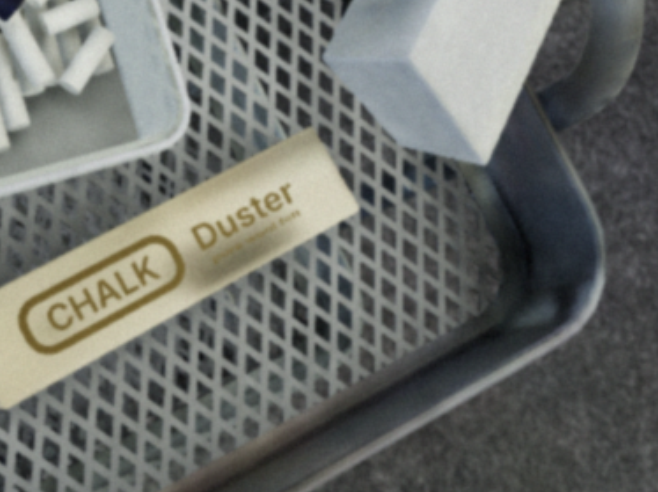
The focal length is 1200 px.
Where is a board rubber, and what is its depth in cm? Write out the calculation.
Location: (176, 266)
Edges: (130, 219), (179, 312)
Apparent size = √((179 - 130)² + (312 - 219)²) = 105 px
True size ≈ 3.7 cm
Depth = focal length · true size / apparent size = 1200 · 3.7 / 105 = 42.3 cm
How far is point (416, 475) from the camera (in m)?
1.130
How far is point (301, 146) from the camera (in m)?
0.457
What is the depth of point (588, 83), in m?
0.435
